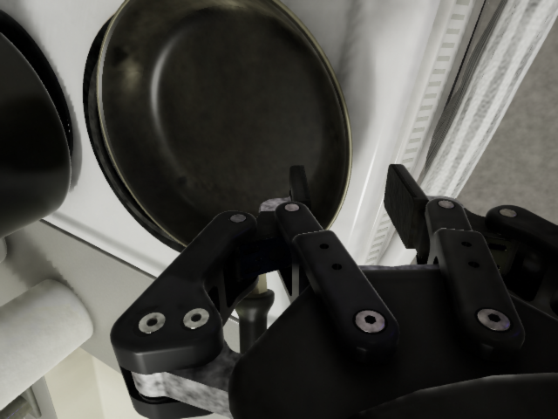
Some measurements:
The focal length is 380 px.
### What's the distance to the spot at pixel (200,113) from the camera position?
11.5 inches

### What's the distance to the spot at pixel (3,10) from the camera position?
14.5 inches

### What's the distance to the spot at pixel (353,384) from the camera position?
2.9 inches

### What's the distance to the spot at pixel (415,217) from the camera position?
5.5 inches

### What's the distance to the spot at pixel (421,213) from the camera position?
5.4 inches

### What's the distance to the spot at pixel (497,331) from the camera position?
3.0 inches

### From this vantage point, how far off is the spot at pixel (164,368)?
3.2 inches

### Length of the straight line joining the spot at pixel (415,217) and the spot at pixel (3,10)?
17.2 inches

